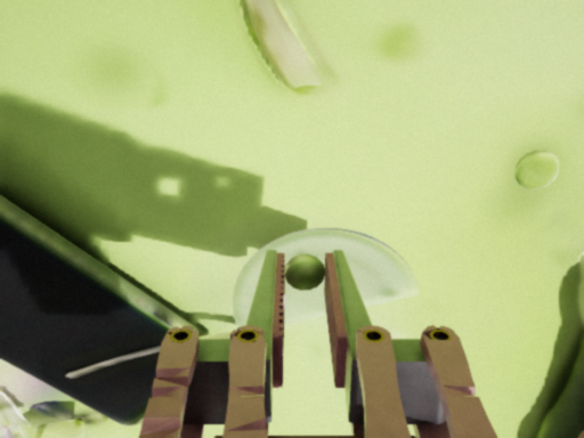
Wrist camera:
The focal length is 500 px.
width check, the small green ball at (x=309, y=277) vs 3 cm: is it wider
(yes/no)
no
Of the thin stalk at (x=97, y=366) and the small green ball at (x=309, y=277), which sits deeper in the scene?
the thin stalk
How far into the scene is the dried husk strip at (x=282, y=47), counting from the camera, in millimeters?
approx. 171 mm
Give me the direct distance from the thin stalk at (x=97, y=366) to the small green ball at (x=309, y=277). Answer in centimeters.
approx. 11.8 cm
